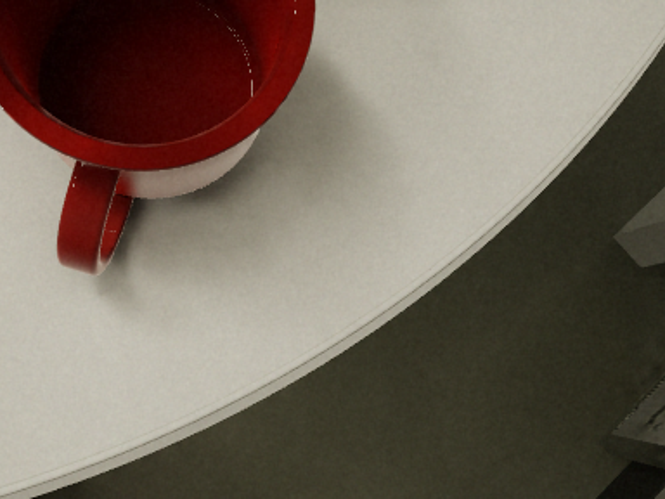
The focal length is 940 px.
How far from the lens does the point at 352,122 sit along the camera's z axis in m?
0.33

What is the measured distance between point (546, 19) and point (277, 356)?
158mm

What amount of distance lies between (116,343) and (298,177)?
8.4cm

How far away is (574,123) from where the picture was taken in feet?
1.13

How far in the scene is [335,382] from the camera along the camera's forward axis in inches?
40.91

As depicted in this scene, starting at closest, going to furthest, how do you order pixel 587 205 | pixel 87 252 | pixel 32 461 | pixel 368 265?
pixel 87 252, pixel 32 461, pixel 368 265, pixel 587 205

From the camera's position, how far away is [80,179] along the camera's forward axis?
25.8cm

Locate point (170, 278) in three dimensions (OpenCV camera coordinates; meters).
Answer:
(-0.055, 0.010, 0.314)

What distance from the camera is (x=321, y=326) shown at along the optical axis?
320mm

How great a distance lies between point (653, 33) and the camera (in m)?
0.35

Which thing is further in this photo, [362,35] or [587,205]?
[587,205]

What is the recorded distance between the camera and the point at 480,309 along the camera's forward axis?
1074mm

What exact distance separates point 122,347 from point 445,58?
15.3 cm

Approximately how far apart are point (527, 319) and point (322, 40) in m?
0.80

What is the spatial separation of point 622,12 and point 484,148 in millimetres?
76

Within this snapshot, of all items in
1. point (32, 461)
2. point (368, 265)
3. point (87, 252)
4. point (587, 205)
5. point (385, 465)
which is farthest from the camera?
point (587, 205)

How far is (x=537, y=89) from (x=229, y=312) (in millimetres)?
138

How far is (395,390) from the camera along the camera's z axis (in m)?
1.05

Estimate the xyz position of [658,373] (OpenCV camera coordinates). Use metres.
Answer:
(0.377, 0.143, 1.096)

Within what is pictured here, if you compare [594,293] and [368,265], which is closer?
[368,265]

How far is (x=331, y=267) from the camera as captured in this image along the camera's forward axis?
32.3 cm

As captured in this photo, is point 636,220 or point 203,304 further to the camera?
point 636,220

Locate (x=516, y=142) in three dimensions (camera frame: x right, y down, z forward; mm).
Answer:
(66, -38, 339)
